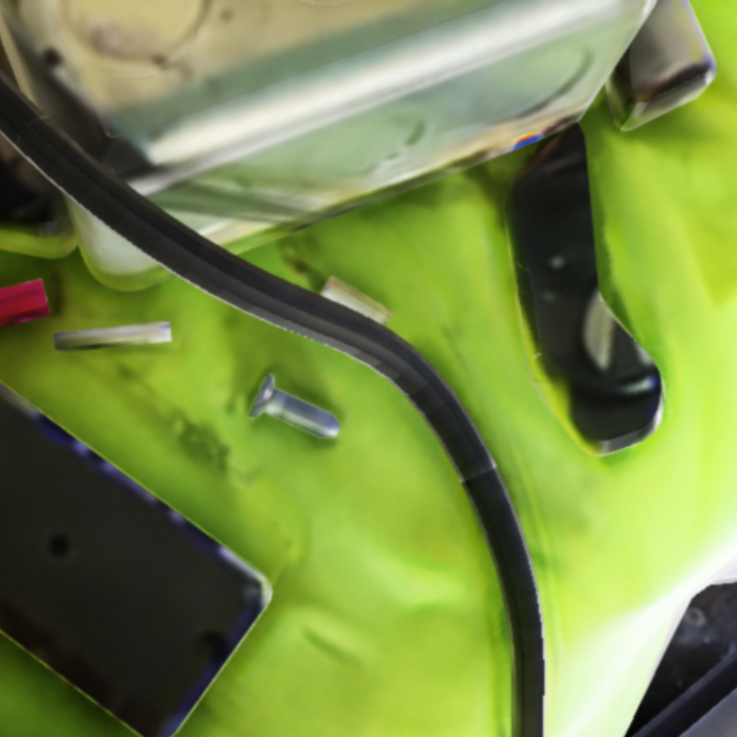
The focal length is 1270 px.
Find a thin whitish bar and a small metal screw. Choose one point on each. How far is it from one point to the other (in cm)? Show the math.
Thin whitish bar: pixel (147, 336), depth ≈ 22.2 cm
Small metal screw: pixel (293, 408), depth ≈ 21.9 cm
Offset in the image plane ≈ 2.8 cm
Depth offset = 22.2 − 21.9 = 0.3 cm
Straight-line distance = √(offset in the image plane² + depth offset²) = √(2.8² + 0.3²) = 2.8 cm
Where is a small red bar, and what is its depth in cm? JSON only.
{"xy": [5, 306], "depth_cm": 21.8}
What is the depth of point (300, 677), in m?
0.21
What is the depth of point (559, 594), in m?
0.22
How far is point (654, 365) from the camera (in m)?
0.22
